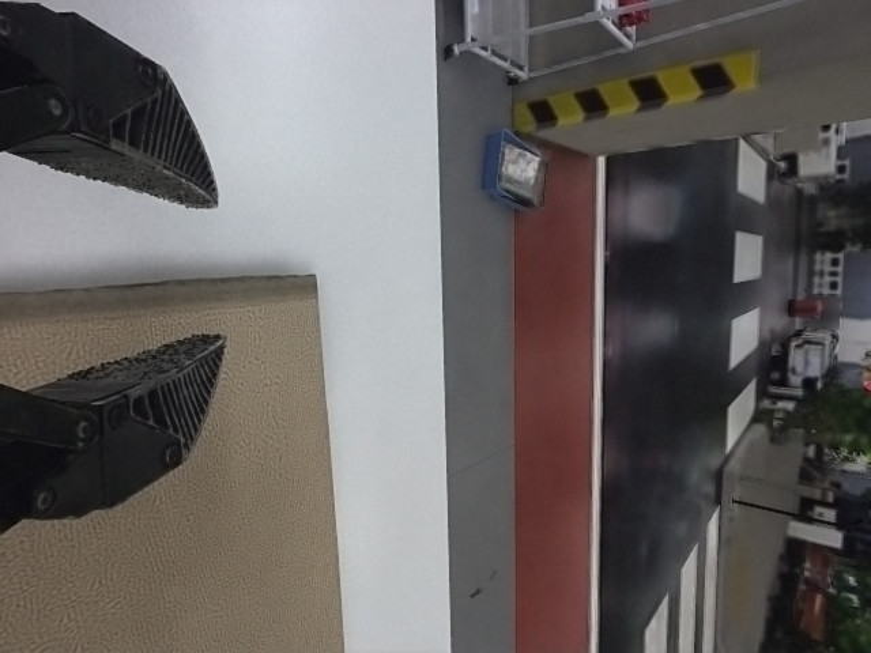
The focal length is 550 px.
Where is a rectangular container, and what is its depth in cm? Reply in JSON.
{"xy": [539, 200], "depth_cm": 198.4}
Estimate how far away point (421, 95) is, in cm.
41.6
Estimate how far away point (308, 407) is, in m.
0.325
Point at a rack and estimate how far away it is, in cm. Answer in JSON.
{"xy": [487, 18], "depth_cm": 174.1}
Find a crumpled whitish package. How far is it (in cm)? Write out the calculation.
Pixel: (521, 163)
Endpoints: (503, 163), (538, 175)
Span in the image = √((538 - 503)² + (175 - 163)²) = 37 px
Real span ≈ 13.9 cm
Distance = focal length · real span / span in the image = 550 · 13.9 / 37 = 206.6 cm
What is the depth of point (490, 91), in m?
1.922
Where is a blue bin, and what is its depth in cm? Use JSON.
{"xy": [496, 147], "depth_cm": 187.5}
